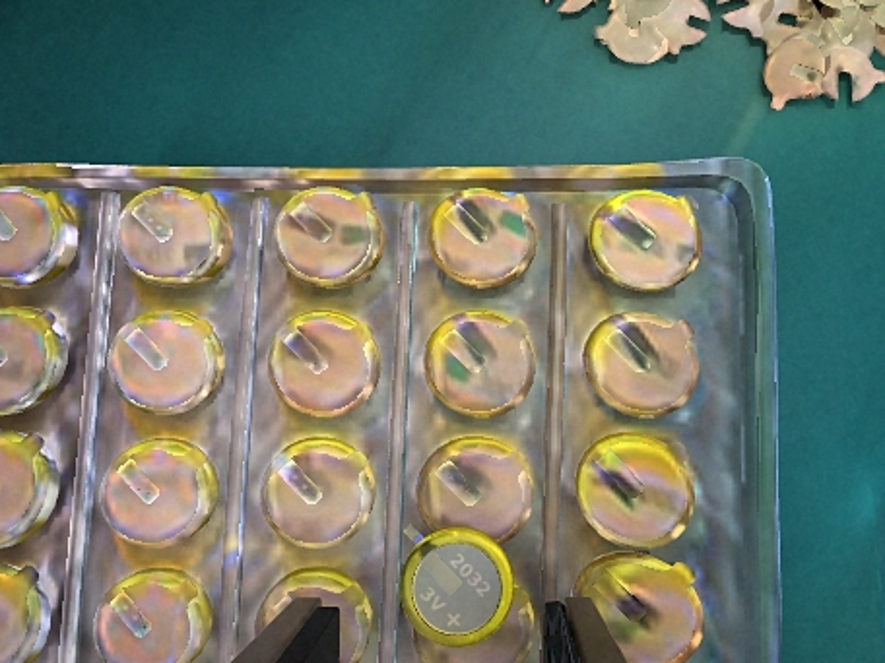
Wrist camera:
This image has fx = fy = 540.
The yellow rimmed round module @ (466, 592) has a depth from the camera of 3.9in.
The yellow rimmed round module @ (466, 592) is approximately 0.8in in width.
